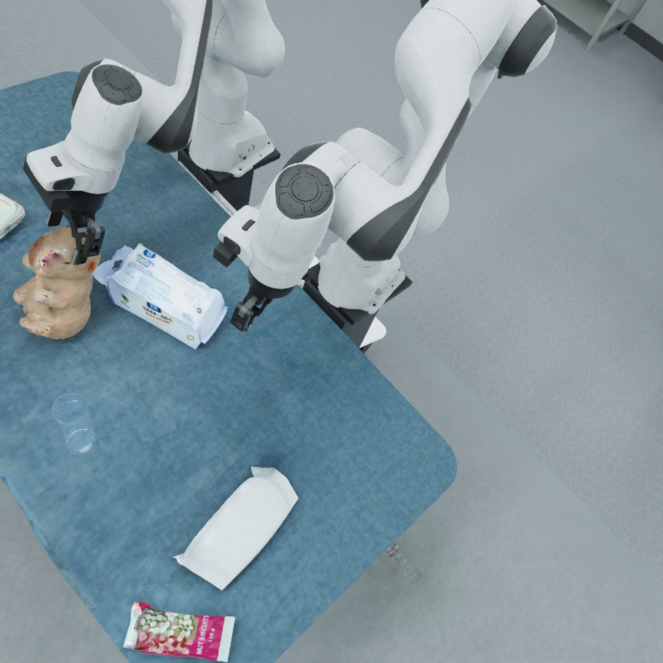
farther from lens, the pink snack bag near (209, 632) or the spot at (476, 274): the spot at (476, 274)
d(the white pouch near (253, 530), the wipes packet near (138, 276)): 54 cm
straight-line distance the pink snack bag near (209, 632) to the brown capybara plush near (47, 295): 64 cm
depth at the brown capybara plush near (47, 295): 109 cm
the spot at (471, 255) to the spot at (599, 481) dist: 104 cm
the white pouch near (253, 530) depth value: 105 cm
